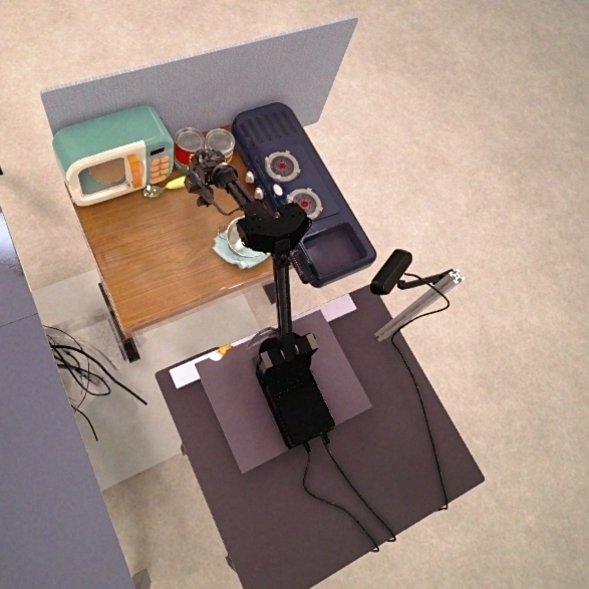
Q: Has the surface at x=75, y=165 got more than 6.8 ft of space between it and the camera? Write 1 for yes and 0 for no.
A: 0
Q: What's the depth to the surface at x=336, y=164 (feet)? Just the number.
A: 7.2
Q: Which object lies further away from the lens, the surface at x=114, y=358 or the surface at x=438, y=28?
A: surface at x=438, y=28
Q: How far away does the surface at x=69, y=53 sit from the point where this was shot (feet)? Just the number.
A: 6.9
